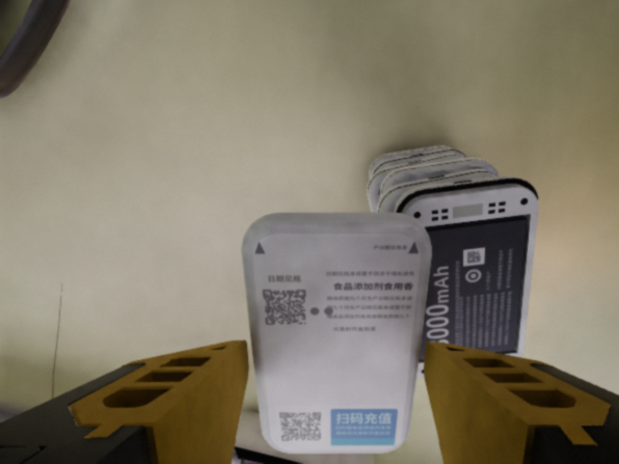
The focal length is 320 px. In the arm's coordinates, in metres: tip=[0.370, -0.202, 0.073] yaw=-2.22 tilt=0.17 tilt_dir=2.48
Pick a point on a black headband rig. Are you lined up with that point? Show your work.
Black headband rig: pixel (15, 59)
Going straight down, the gripper lands at: (334, 224)
Offset right in the image ≈ -0.166 m
Offset up in the image ≈ 0.106 m
Image right, in the arm's axes = (cos(yaw), sin(yaw)) = (cos(-2.22), sin(-2.22)) = (-0.605, -0.797)
Image up, in the arm's axes = (-sin(yaw), cos(yaw)) = (0.797, -0.605)
Move = offset right * image right + offset up * image up = -0.166 * (-0.605, -0.797) + 0.106 * (0.797, -0.605) = (0.185, 0.068) m
New position = tip + move = (0.370, -0.202) + (0.185, 0.068) = (0.555, -0.134) m
Distance to move = sqrt(0.185^2 + 0.068^2) = 0.197 m
Lined up (within 0.02 m)? 0.197 >= 0.02, so no
